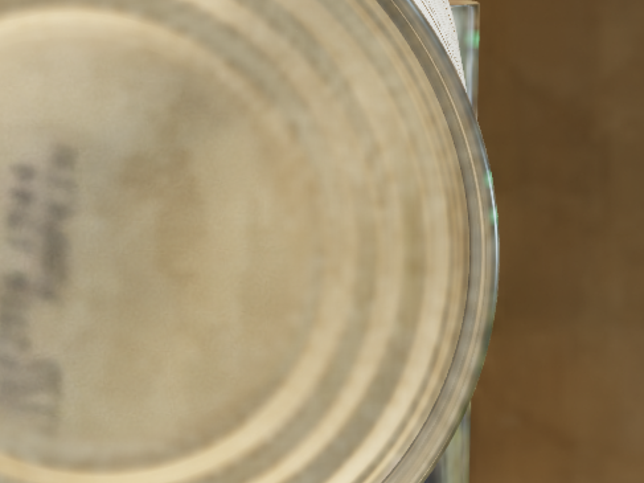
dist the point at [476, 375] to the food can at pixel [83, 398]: 37 mm
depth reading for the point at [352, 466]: 132 mm
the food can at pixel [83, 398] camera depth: 133 mm
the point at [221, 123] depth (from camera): 125 mm
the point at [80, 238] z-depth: 129 mm
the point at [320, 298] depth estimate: 129 mm
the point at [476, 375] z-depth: 126 mm
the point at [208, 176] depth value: 127 mm
